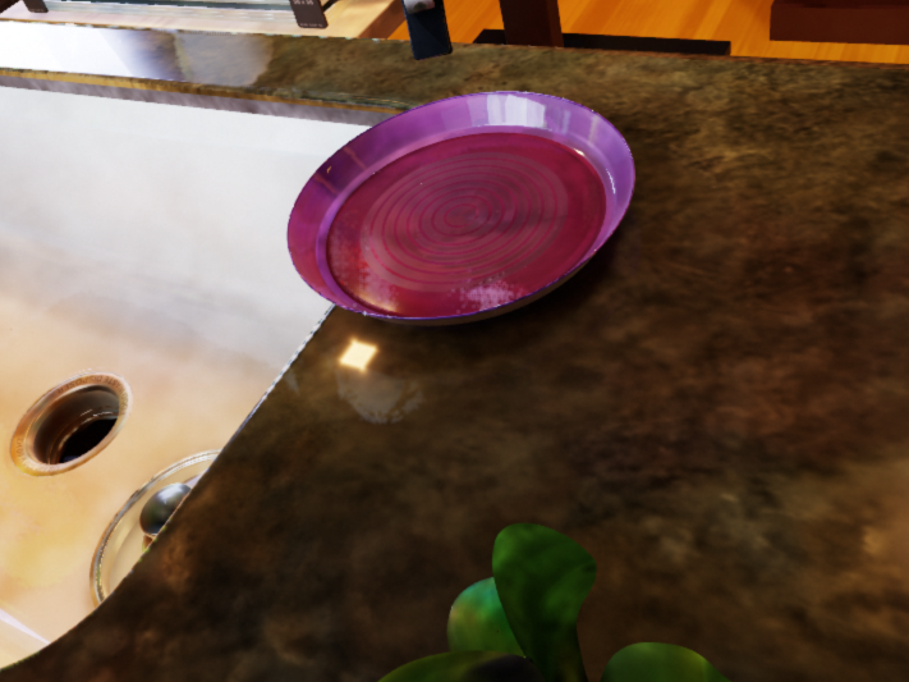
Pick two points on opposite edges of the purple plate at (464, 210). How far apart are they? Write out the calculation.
Physical size ≈ 18.8 cm
Opposite edges: (289, 253), (635, 166)
Apparent size = √((635 − 289)² + (253 − 166)²) = 357 px
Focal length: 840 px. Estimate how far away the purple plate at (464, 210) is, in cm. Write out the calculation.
Depth = focal length × physical size / apparent size = 840 × 18.8 / 357 = 44.2 cm
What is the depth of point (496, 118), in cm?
50.8
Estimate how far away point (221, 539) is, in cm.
35.1
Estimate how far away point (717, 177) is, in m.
0.436
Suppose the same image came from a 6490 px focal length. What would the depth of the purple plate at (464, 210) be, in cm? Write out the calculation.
Depth = focal length × physical size / apparent size = 6490 × 18.8 / 357 = 341.8 cm
